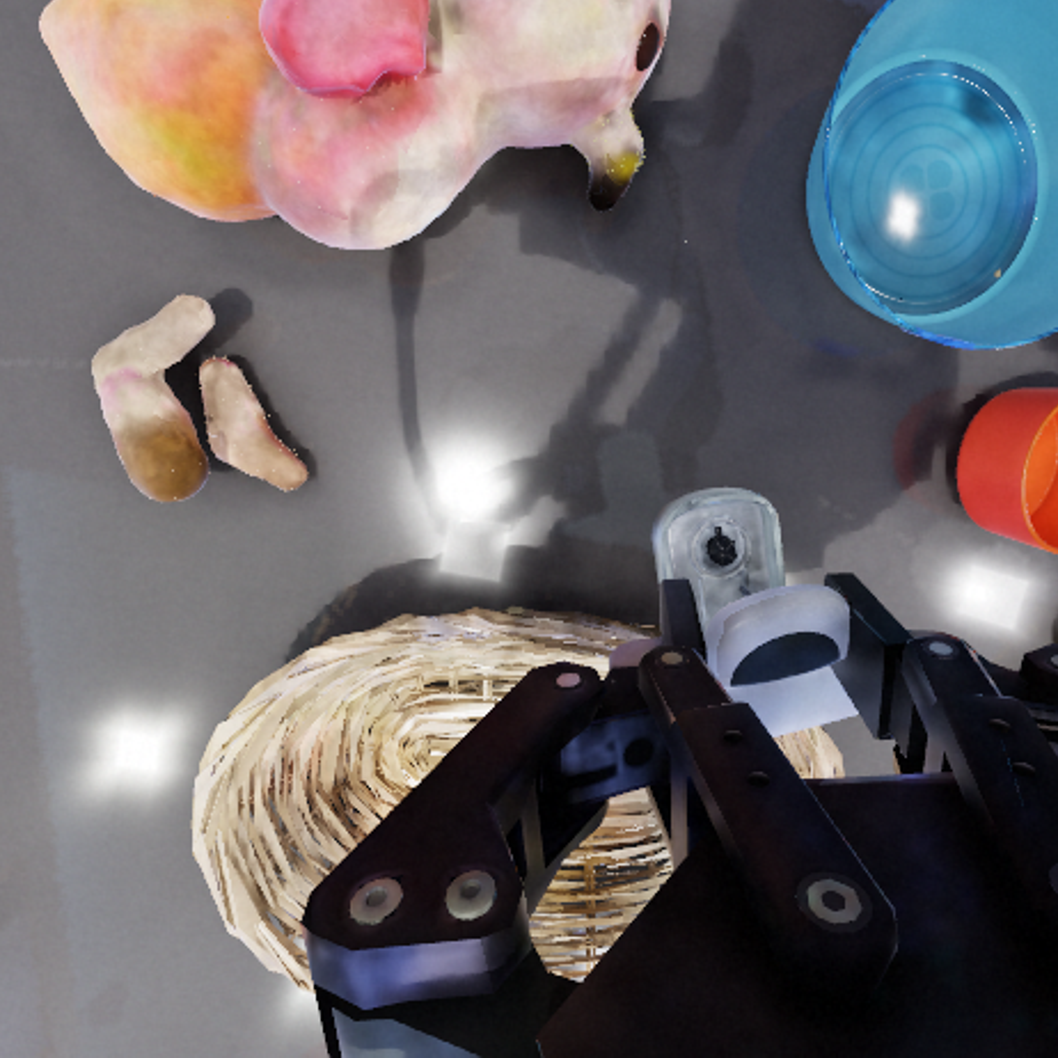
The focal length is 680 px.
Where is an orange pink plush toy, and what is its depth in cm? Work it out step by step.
Location: (253, 76)
Edges: (78, 104), (632, 104)
Span in the image = 632 - 78 = 554 px
True span ≈ 14.9 cm
Distance from the camera = focal length × true span / span in the image = 680 × 14.9 / 554 = 18.3 cm
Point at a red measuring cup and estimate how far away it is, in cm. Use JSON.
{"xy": [1043, 443], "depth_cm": 28.5}
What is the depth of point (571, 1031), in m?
0.063
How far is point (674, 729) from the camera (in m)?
0.099
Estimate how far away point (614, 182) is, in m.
0.226
